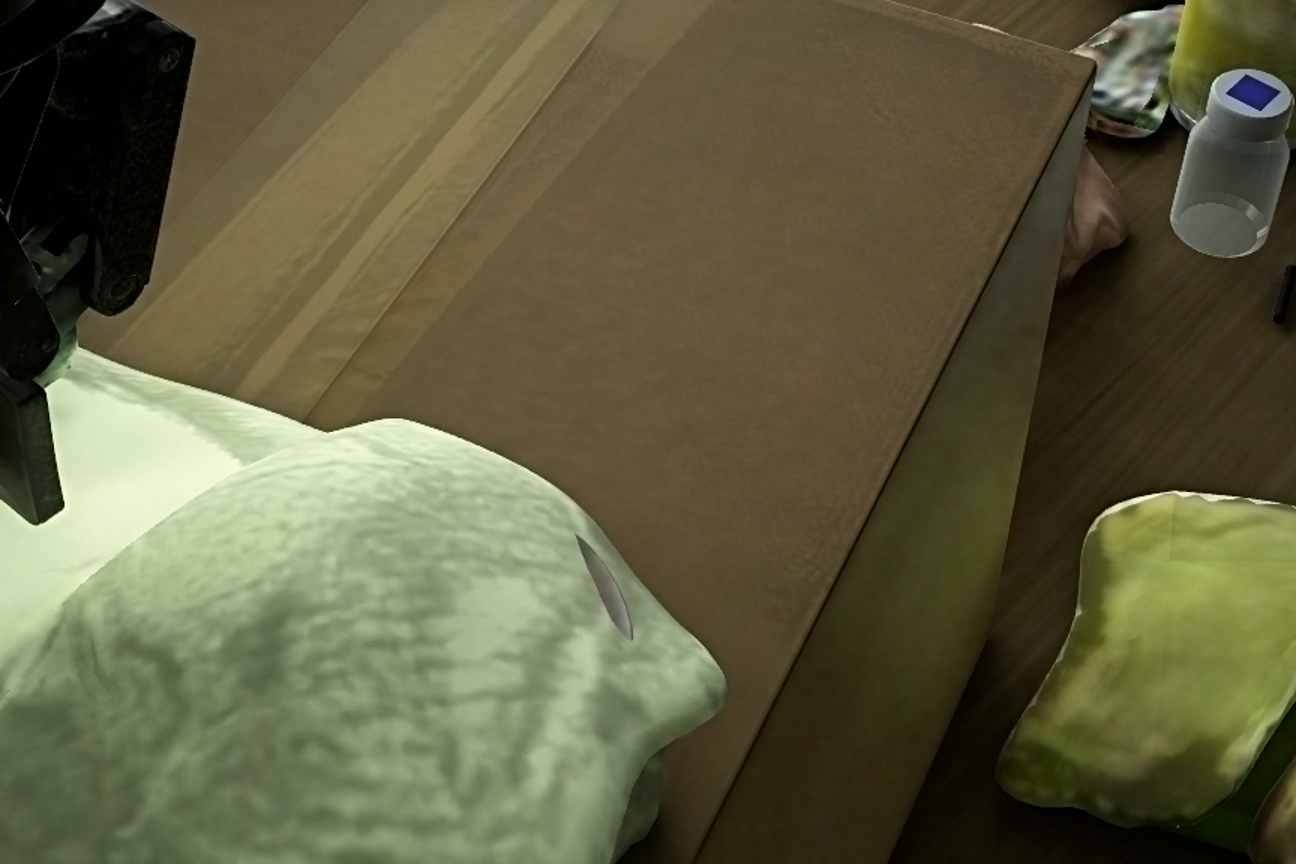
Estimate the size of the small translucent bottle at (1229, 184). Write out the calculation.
Actual size ≈ 7.6 cm
Opposite edges: (1212, 254), (1258, 70)
Size in the image = √((1258 − 1212)² + (254 − 70)²) = 190 px
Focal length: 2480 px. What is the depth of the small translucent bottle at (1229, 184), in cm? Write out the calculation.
Depth = focal length × actual size / size in the image = 2480 × 7.6 / 190 = 99.2 cm
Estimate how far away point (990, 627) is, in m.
0.870
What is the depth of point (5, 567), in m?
0.512
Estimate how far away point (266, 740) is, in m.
0.455
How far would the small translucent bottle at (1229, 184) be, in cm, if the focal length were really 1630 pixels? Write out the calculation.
Depth = focal length × actual size / size in the image = 1630 × 7.6 / 190 = 65.2 cm
